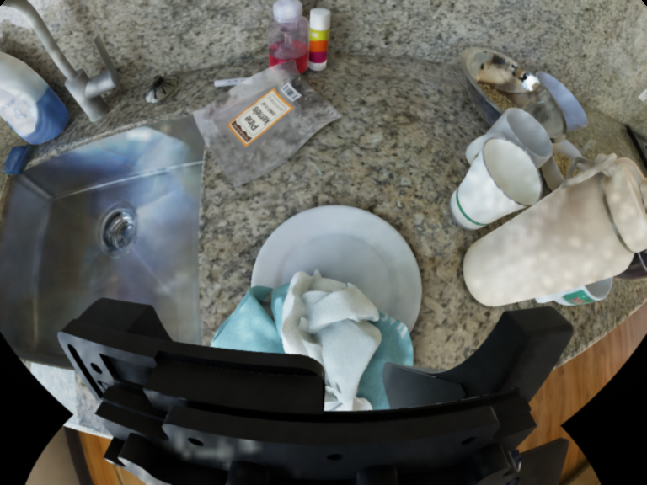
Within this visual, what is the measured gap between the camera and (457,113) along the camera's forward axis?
0.410 m

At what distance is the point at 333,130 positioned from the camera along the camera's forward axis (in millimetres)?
373

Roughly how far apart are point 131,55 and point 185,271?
0.424 meters

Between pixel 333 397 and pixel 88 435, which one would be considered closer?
pixel 333 397

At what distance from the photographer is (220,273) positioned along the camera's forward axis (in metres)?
0.300

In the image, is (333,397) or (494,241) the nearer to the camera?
(333,397)

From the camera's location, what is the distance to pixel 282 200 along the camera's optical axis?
0.333 metres

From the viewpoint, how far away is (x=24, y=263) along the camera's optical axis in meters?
0.382

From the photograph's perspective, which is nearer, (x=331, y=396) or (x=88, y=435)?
(x=331, y=396)

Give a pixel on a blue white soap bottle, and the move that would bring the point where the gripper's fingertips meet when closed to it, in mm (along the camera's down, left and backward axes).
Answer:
(47, 118), offset (-317, 536, -149)

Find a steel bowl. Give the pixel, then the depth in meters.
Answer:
(483,62), 0.410 meters

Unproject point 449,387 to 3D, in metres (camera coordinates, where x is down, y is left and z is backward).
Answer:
(0.047, -0.041, -0.074)

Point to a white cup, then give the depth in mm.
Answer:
(506, 166), 290 mm

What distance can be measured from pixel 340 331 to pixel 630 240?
239mm

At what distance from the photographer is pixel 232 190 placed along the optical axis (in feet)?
1.095

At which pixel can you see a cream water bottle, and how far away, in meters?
[538,239], 0.185 meters

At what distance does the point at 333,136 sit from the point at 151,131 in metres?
0.335

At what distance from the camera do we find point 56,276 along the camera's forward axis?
43.1cm

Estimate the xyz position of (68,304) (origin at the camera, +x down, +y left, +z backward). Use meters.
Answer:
(0.137, 0.565, -0.416)

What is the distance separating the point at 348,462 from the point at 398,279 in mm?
286

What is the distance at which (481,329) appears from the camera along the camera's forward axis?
297 mm
